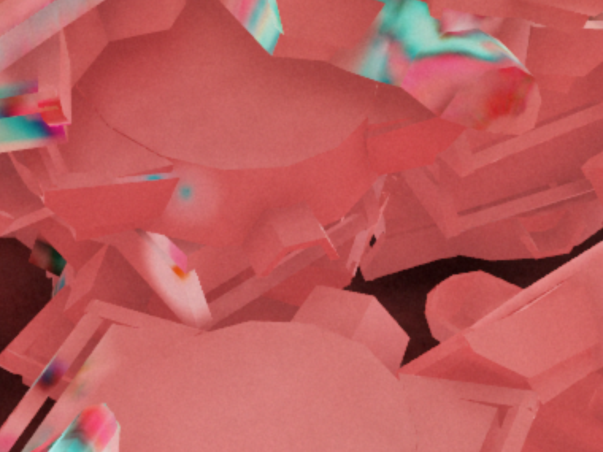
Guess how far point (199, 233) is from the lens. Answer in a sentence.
The depth of point (199, 233) is 6.5 inches.
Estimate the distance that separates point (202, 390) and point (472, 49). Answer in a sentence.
The Euclidean distance from point (202, 390) to point (472, 49) measures 2.0 inches.
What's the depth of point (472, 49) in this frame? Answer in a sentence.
Along the camera's viewing axis, point (472, 49) is 6.4 inches out.
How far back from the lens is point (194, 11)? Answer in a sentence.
The range from the camera to point (194, 11) is 7.0 inches.
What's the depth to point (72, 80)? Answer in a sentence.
The z-distance from the camera to point (72, 80) is 6.4 inches.
